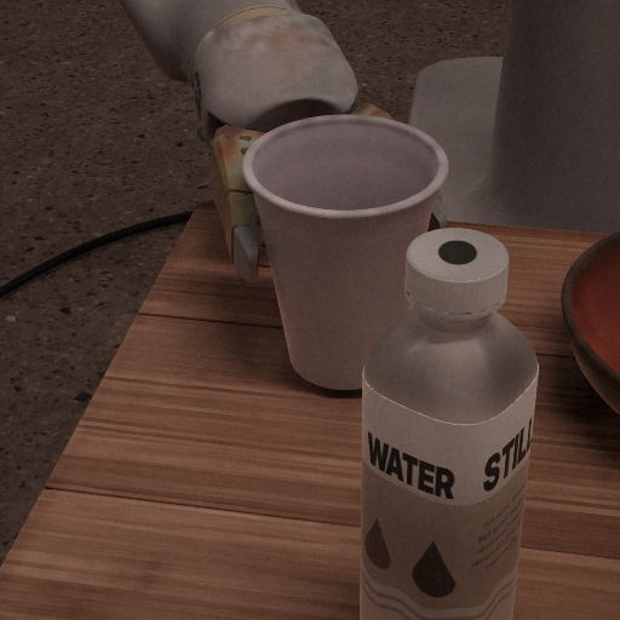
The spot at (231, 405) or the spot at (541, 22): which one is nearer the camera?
the spot at (231, 405)
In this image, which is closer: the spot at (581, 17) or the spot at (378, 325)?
the spot at (378, 325)
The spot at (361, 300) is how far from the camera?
approx. 26.3 inches
